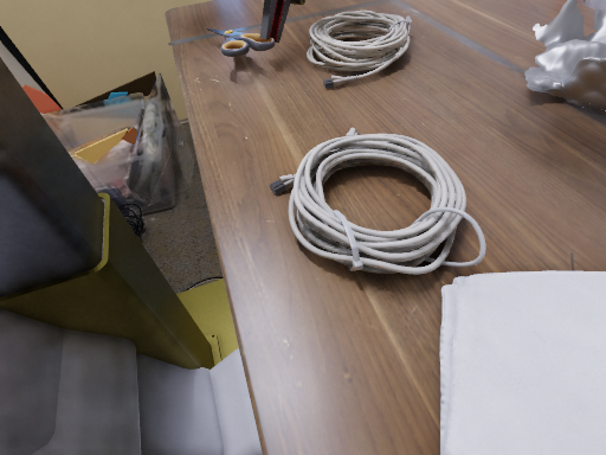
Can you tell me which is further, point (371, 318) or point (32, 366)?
point (32, 366)

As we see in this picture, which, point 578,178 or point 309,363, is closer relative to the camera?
point 309,363

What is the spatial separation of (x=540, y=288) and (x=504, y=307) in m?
0.033

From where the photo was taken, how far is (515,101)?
45.5 centimetres

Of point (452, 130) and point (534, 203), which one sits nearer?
point (534, 203)

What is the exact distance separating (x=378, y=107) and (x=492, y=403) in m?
0.371

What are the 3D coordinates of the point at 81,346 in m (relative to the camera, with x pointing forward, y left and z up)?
(0.449, 0.284, -0.152)

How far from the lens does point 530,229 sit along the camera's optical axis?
31.7 cm

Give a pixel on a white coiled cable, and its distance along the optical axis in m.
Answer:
[356,56], 0.520 m

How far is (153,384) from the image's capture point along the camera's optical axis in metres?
0.537

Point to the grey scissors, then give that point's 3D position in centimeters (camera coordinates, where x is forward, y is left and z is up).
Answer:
(236, 43), at (54.3, 10.3, 28.5)

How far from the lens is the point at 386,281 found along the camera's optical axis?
0.960ft

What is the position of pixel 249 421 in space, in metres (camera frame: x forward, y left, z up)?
(0.600, 0.092, -0.331)

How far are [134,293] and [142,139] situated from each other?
1263mm

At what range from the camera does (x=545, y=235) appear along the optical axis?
31.2 centimetres

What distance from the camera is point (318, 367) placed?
25.0 cm

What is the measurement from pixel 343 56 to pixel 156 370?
56.9 centimetres

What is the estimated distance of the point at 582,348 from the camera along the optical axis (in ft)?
0.717

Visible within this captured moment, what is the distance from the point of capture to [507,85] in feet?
1.577
